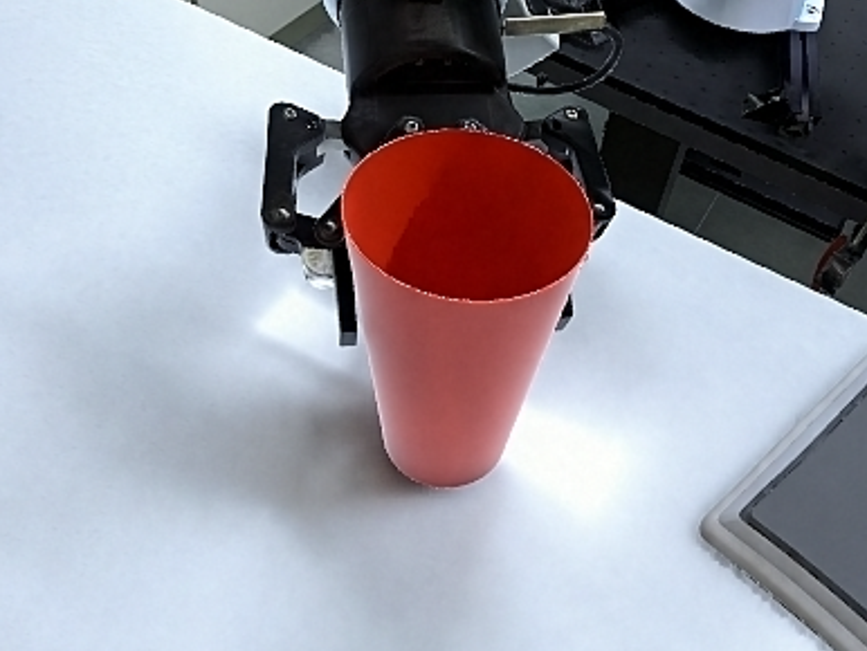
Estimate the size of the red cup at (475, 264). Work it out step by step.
True size ≈ 13.4 cm
Edges: (450, 130), (509, 439)
Size in pixels = √((509 − 450)² + (439 − 130)²) = 315 px
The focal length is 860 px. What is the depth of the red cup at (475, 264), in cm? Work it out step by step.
Depth = focal length × true size ÷ size in pixels = 860 × 13.4 ÷ 315 = 36.6 cm
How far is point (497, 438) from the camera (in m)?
0.37
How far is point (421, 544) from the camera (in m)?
0.38
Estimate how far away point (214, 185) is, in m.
0.49
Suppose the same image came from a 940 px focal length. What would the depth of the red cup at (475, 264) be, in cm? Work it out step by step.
Depth = focal length × true size ÷ size in pixels = 940 × 13.4 ÷ 315 = 40.0 cm
